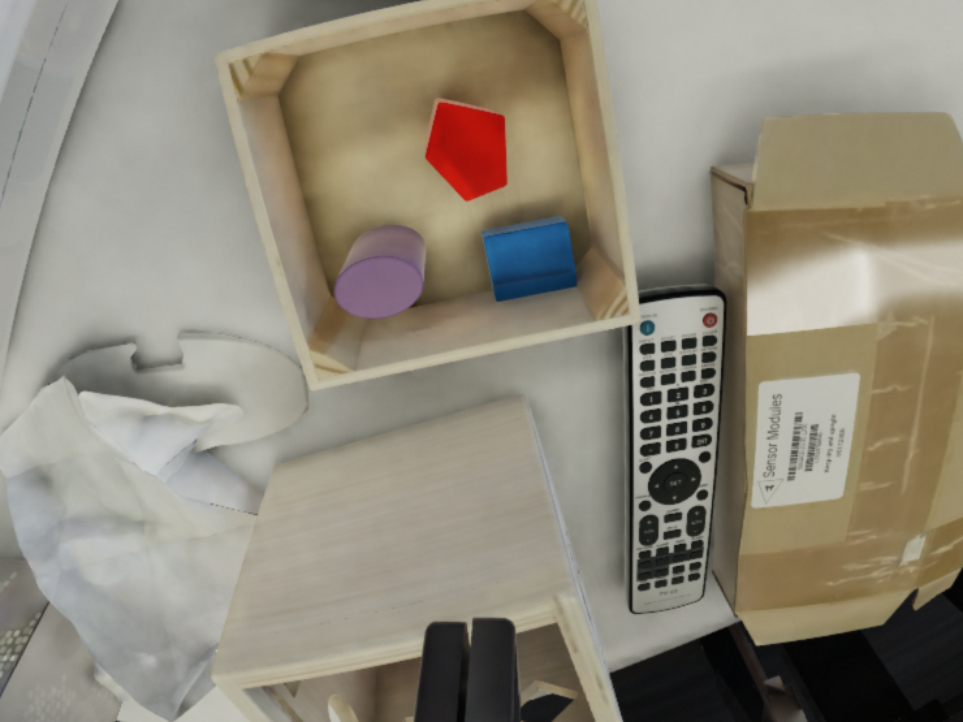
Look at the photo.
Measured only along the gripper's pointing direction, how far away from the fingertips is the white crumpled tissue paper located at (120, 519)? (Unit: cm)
That'd be 15.6 cm.
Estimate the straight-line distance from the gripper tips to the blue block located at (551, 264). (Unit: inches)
The blue block located at (551, 264) is 7.8 in away.
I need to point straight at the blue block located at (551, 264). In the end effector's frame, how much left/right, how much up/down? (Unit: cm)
Aligning the claw with the blue block located at (551, 264) in gripper coordinates takes 1.7 cm to the right and 1.8 cm down.
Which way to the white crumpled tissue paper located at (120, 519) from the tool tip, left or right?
Hmm, left.
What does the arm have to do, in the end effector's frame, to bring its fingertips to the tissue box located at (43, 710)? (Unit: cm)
Using the gripper's own axes, the move from the fingertips to the tissue box located at (43, 710) is 27.3 cm to the left, 21.9 cm down and 5.8 cm forward.
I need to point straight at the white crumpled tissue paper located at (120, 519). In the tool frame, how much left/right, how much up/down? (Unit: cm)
The in-plane displacement from the gripper axis to the white crumpled tissue paper located at (120, 519) amounts to 22.3 cm to the left and 14.7 cm down.
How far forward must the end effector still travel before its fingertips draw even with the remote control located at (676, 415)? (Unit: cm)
Something like 19.6 cm.
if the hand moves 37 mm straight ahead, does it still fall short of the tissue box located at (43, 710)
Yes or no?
yes
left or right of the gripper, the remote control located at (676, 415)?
Right.
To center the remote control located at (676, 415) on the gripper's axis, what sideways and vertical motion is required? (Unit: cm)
The sideways and vertical offset from the gripper's axis to the remote control located at (676, 415) is 7.9 cm to the right and 9.8 cm down.
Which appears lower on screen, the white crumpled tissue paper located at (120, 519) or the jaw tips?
The jaw tips are lower in the picture.
